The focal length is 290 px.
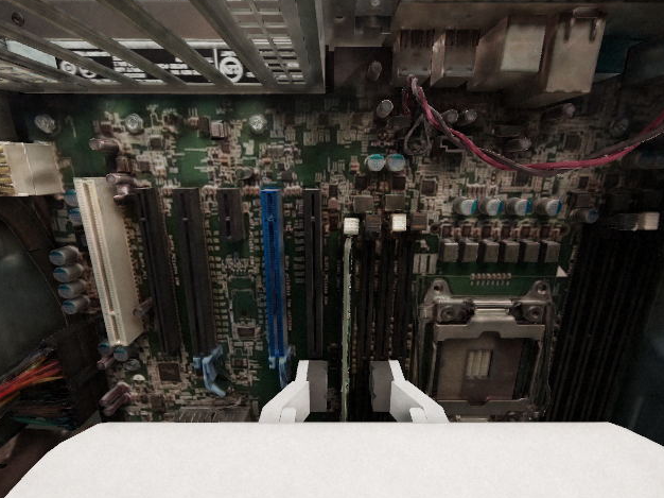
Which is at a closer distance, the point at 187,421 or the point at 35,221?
the point at 35,221

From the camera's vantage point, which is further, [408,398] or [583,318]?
[583,318]

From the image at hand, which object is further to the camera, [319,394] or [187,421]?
[187,421]

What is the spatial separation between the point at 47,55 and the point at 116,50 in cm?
8.3

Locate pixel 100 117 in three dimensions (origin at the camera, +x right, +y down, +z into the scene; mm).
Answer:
(-109, -62, 135)

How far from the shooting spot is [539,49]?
0.334 ft

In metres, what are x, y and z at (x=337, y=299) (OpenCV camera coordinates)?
(0.003, 0.028, 0.159)

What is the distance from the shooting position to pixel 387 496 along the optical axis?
3.09 inches

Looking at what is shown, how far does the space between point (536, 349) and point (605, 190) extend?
0.090 meters

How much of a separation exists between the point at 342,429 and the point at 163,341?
0.111 m

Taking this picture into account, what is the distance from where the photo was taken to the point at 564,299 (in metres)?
0.159

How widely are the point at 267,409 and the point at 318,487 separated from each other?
4.2cm

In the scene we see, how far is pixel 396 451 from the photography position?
0.090m

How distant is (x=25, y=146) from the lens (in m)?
0.127

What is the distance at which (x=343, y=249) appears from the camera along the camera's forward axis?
0.498 ft

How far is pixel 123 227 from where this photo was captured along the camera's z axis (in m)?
0.149

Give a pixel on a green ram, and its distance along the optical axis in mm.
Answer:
(349, 267), 131 mm

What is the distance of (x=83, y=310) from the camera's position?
162mm
